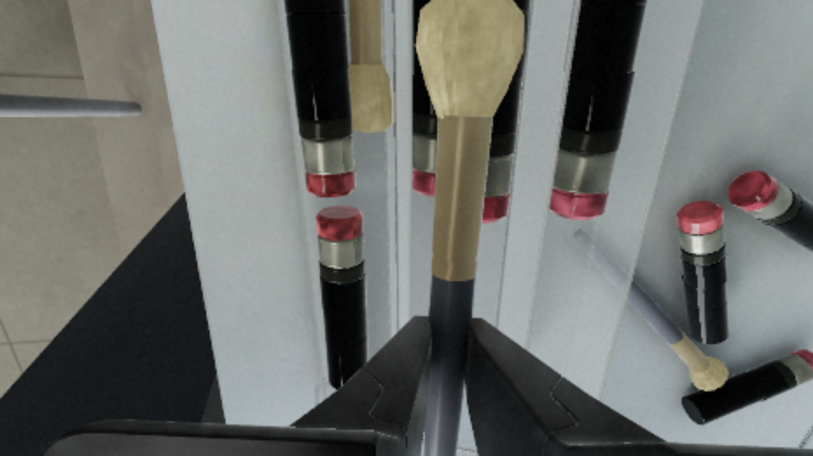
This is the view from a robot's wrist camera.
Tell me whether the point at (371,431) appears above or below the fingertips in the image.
below

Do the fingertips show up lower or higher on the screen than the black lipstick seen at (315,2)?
lower

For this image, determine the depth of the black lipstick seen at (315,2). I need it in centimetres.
about 12 cm

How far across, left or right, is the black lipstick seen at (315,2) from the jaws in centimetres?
left 4 cm

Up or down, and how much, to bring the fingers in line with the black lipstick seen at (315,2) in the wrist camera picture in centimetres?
up 8 cm

